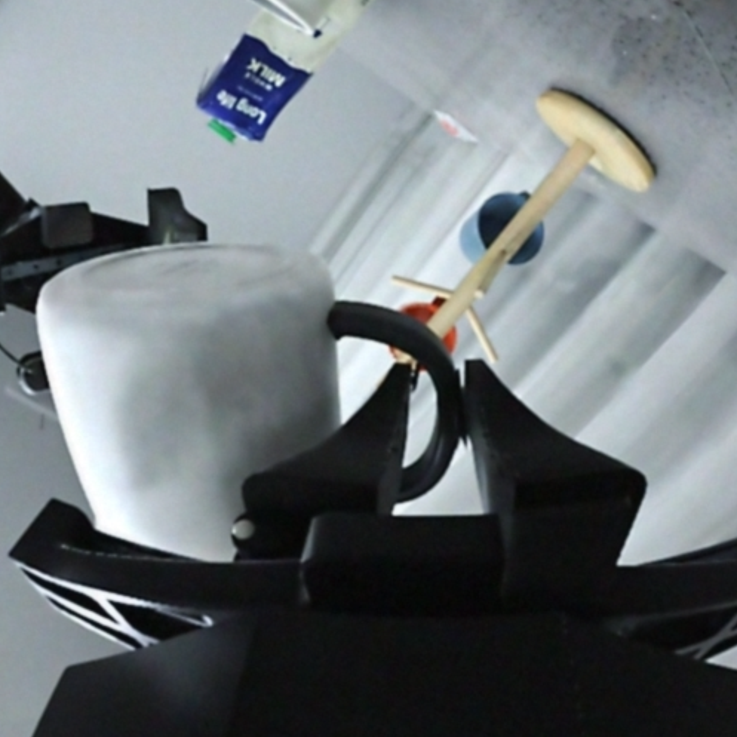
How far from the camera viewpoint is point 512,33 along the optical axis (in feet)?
0.740

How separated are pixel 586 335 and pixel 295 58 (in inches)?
18.42

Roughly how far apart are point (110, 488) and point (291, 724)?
0.087 metres

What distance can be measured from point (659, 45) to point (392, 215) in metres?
1.155

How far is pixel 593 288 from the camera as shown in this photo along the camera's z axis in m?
0.594

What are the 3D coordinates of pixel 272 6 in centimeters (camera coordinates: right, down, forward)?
(-6.3, -19.8, 17.6)

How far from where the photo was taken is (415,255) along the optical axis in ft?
3.303

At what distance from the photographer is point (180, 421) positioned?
0.271 ft

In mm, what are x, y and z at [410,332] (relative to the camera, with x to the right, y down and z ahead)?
(10, -9, 105)

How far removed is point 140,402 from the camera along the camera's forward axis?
7.9 centimetres

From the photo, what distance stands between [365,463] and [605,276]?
0.648 m

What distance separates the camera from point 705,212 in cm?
25.4

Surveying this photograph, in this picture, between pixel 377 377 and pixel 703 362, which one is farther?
pixel 377 377

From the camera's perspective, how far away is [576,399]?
0.530 m

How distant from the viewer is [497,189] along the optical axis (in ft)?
2.681

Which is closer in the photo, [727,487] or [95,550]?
[95,550]

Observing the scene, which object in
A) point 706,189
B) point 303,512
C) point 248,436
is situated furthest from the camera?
point 706,189
